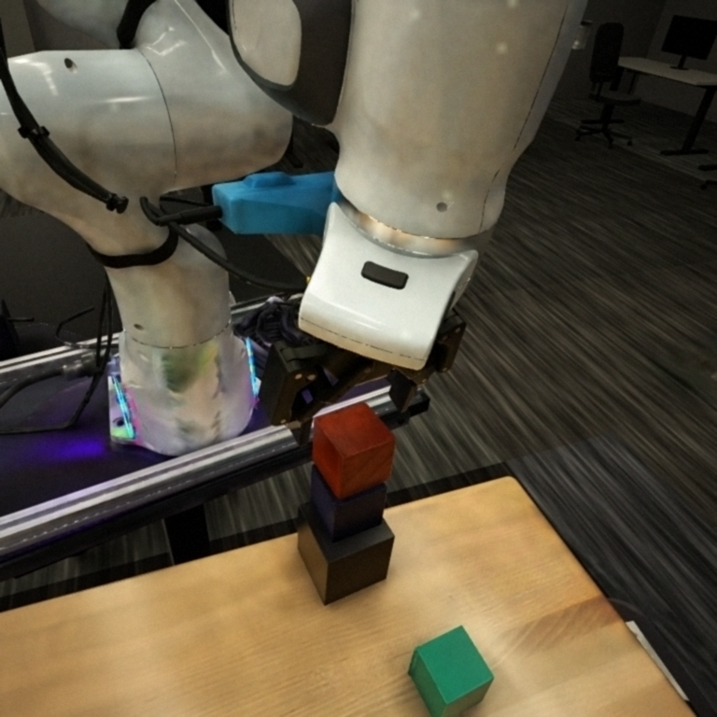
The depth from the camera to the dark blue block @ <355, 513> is 450 millimetres.
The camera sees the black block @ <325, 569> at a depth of 455 millimetres.
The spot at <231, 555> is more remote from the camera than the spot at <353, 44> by 301 millimetres.
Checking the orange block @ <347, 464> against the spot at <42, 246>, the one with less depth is the orange block @ <347, 464>.
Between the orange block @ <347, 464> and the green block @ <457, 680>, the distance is 181 millimetres.
